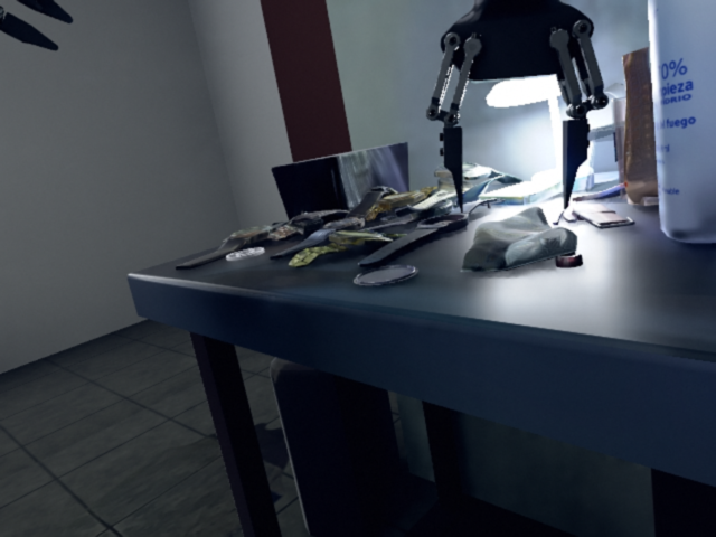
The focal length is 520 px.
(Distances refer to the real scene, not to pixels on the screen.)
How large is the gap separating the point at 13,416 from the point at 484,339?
2044 mm

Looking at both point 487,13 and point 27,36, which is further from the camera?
point 27,36

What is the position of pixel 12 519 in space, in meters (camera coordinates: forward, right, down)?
(1.198, -0.789, 0.574)

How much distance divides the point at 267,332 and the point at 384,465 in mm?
758

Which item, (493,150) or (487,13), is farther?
(493,150)

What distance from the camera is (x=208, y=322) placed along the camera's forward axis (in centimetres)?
46.0

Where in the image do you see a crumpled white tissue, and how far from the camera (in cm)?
(498, 250), 32.6 cm

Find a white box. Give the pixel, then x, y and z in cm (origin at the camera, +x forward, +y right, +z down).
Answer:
(537, 191), at (54.7, 18.7, -8.0)

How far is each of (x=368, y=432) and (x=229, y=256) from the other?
0.556 meters

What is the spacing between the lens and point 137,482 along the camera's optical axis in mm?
1255

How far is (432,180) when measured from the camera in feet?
2.803

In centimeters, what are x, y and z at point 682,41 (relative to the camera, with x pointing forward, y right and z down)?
(28.4, 17.6, -12.3)

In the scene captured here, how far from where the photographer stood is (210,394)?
61.1 cm

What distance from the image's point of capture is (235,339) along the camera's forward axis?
431 millimetres

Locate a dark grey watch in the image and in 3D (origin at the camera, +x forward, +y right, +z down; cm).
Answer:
(460, 223), at (47.1, 9.2, -4.1)

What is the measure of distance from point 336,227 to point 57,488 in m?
1.181

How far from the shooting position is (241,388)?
0.618 meters

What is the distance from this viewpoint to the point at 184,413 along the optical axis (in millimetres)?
1579

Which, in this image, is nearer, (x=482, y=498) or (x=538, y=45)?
(x=538, y=45)

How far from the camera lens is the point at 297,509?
41.49 inches
